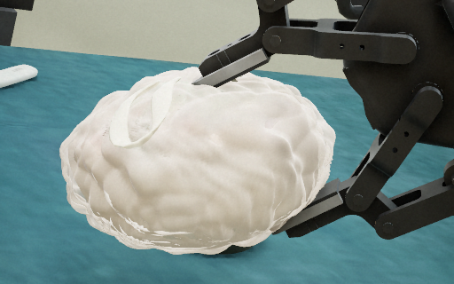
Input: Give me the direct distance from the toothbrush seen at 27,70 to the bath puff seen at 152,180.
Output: 0.438 meters or so.
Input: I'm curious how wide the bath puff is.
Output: It's about 0.076 meters across.
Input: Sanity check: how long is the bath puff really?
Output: Probably 0.126 meters.
